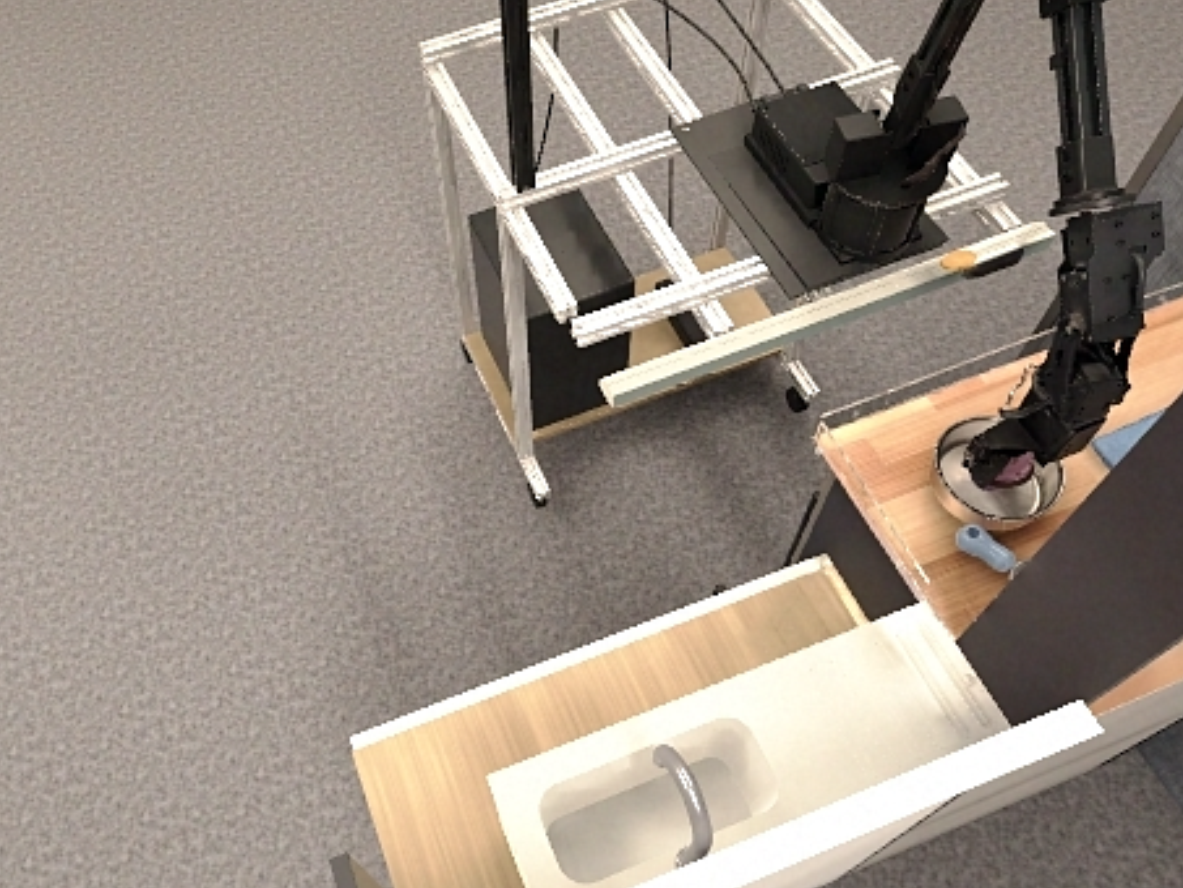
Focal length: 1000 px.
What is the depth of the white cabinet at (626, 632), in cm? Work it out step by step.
Real size ~ 45.4 cm
Endpoints: (350, 740), (811, 560)
Size in pixels = sqrt((811 - 350)**2 + (740 - 560)**2) = 495 px
Distance from the camera = focal length * real size / size in pixels = 1000 * 45.4 / 495 = 91.7 cm
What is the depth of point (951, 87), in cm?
192.5
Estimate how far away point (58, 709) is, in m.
1.43
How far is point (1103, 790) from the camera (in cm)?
127.2
